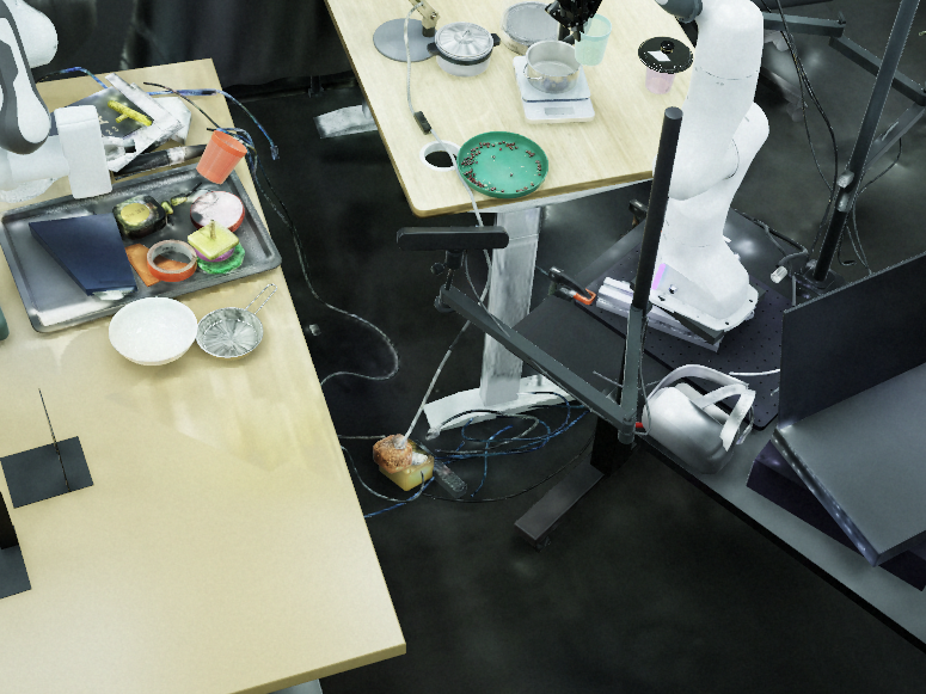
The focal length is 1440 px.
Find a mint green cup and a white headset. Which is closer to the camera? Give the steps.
Mint green cup: pixel (595, 29), depth ≈ 294.7 cm
White headset: pixel (701, 419), depth ≈ 255.6 cm
Depths: 255.6 < 294.7
Closer: white headset
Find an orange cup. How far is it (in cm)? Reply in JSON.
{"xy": [225, 160], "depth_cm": 285.6}
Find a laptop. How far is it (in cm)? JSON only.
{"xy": [913, 474], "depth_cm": 247.6}
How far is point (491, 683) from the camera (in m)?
3.071
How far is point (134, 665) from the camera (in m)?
2.229
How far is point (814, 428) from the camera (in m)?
2.517
